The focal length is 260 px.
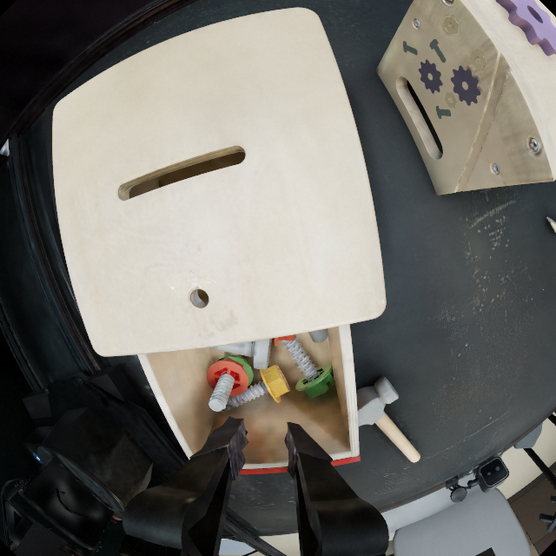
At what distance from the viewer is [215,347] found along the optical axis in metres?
0.191

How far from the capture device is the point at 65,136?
0.092 m

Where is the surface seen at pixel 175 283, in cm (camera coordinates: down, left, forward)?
(0.2, 4.3, 10.4)

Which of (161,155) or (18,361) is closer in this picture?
(161,155)

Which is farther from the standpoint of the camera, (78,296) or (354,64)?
(354,64)

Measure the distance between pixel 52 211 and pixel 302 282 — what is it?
0.973 feet

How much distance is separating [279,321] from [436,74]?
0.582 ft

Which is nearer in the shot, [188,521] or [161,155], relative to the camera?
[188,521]

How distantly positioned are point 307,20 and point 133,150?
0.323ft

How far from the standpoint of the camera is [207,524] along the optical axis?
0.238 feet

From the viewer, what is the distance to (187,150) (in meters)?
0.093

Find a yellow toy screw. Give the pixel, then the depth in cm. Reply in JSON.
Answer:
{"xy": [281, 387], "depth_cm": 19.0}

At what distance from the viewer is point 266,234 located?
9.8 centimetres

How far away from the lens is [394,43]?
0.123 m

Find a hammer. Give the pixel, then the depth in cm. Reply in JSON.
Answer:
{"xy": [377, 397], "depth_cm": 20.9}

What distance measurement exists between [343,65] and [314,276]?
20.4 centimetres

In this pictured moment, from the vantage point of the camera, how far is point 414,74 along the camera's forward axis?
12.9 centimetres

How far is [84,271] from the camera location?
4.16 inches

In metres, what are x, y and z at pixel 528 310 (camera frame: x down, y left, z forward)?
(0.038, -0.296, 0.208)
